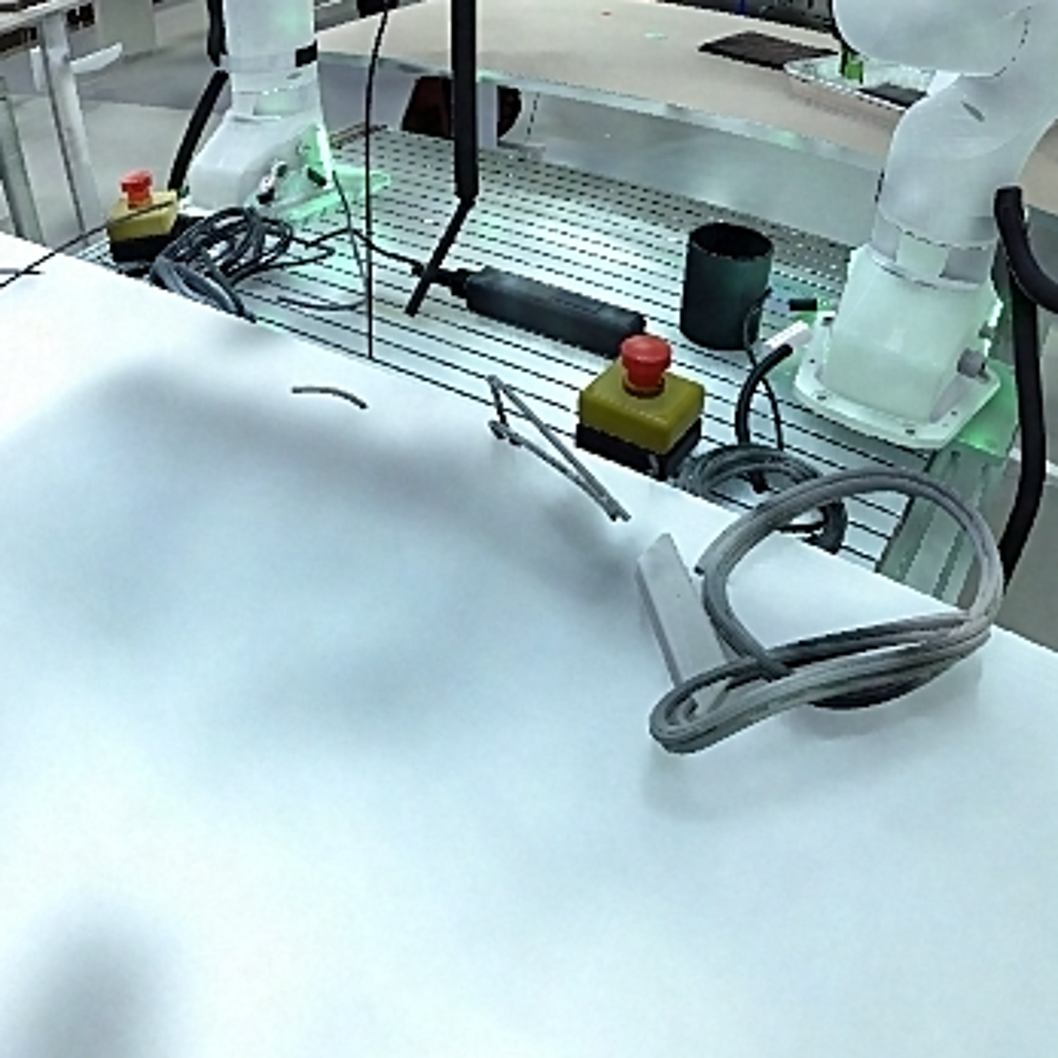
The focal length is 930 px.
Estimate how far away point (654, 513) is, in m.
0.526
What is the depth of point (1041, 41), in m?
0.572
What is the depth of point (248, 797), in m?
0.384
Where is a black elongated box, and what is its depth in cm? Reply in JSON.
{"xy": [574, 315], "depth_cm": 81.7}
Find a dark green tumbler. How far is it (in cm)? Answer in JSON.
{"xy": [733, 251], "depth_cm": 85.2}
